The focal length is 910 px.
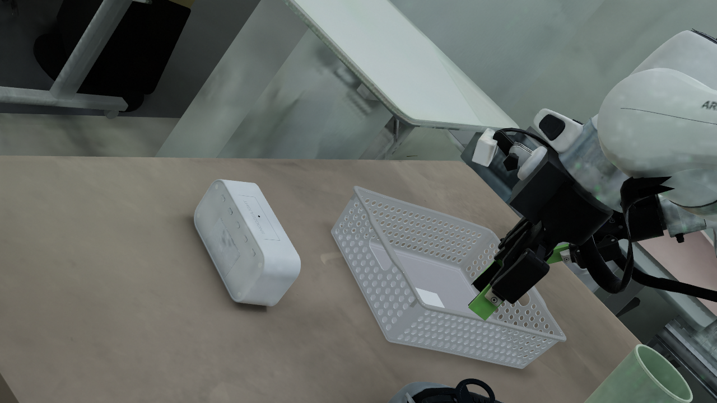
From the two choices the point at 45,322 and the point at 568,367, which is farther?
the point at 568,367

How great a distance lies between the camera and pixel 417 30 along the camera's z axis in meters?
2.383

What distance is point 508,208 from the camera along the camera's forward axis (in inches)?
68.21

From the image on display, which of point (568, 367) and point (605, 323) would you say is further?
point (605, 323)

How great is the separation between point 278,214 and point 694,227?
0.557 metres

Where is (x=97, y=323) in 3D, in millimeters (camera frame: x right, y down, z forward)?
(-226, 106, 783)

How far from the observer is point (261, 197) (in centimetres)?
98.2

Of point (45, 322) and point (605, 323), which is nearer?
point (45, 322)

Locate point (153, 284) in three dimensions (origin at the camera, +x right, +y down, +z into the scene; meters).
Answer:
(-0.198, 0.080, 0.873)

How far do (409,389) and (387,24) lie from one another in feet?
4.844

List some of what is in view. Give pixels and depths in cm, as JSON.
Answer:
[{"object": "white rounded box", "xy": [257, 248], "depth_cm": 91.3}, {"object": "white basket", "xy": [413, 305], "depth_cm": 103.7}]

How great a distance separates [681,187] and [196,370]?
0.451 m

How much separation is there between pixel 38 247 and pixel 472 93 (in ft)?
5.119

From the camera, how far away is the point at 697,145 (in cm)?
69.3

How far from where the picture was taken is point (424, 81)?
2.033 metres

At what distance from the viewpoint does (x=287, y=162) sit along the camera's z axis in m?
1.272

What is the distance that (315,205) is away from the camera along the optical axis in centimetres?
122.3

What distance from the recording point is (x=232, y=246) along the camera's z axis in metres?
0.944
